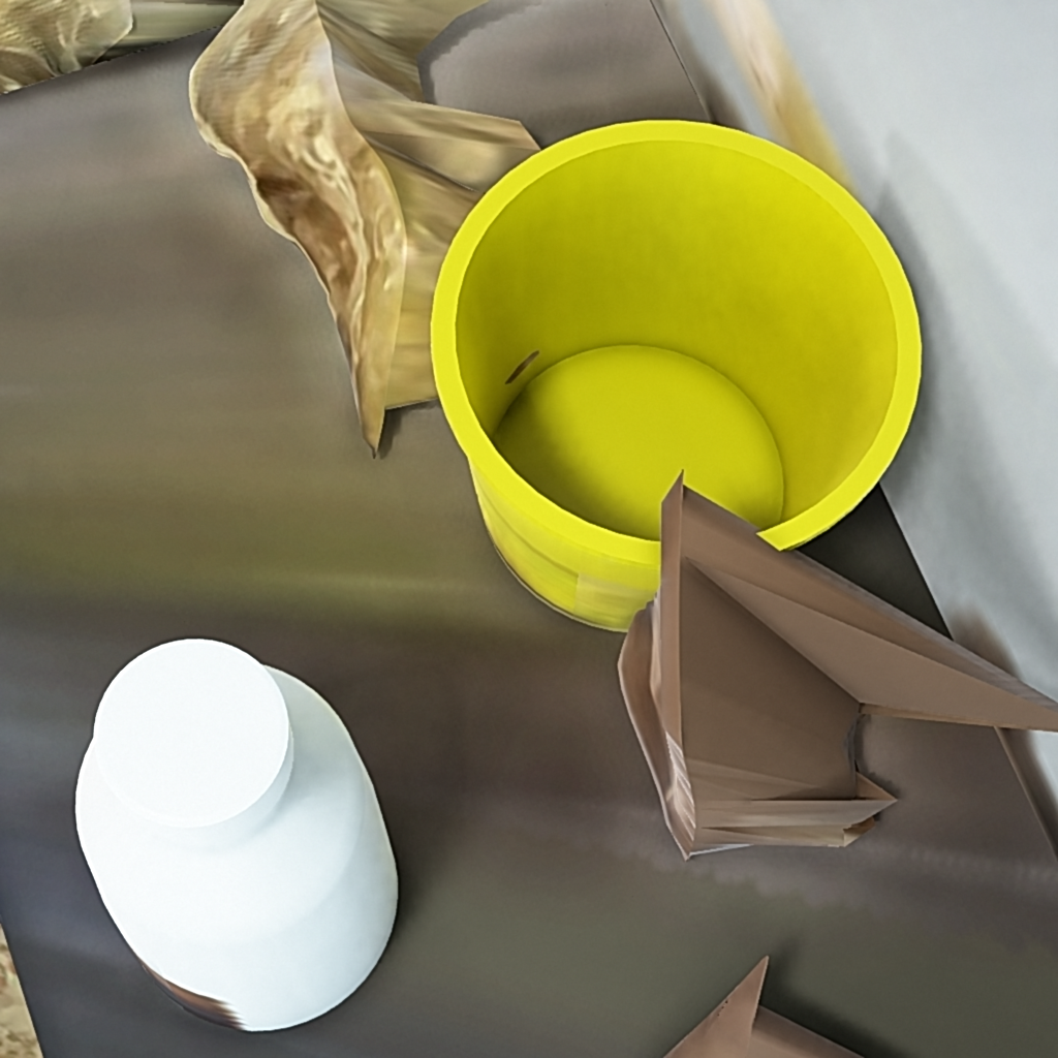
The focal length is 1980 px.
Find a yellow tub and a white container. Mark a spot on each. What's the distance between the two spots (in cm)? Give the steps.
Yellow tub: at (743, 304), depth ≈ 52.5 cm
White container: at (186, 821), depth ≈ 34.1 cm
Difference across the image ≈ 16.0 cm
Depth difference = 52.5 − 34.1 = 18.4 cm
Distance = √(difference across the image² + depth difference²) = √(16.0² + 18.4²) = 24.4 cm
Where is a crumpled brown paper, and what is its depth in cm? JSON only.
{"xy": [738, 616], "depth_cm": 44.8}
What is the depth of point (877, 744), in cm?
52.5
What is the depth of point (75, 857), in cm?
50.5
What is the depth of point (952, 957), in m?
0.51
